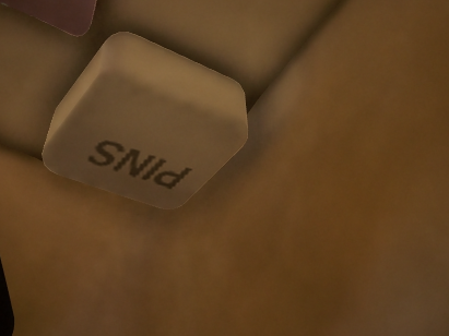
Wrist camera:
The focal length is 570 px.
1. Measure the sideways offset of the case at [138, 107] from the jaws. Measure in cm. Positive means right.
-3.0
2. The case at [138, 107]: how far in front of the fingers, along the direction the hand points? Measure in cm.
6.7
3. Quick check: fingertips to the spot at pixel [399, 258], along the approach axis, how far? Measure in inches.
1.3
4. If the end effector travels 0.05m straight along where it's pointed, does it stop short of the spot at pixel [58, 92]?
Yep
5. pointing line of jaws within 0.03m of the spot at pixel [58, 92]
Nope
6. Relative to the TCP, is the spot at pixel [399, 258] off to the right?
Yep
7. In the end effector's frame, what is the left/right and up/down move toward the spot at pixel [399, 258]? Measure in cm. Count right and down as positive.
[2.8, 2.5]
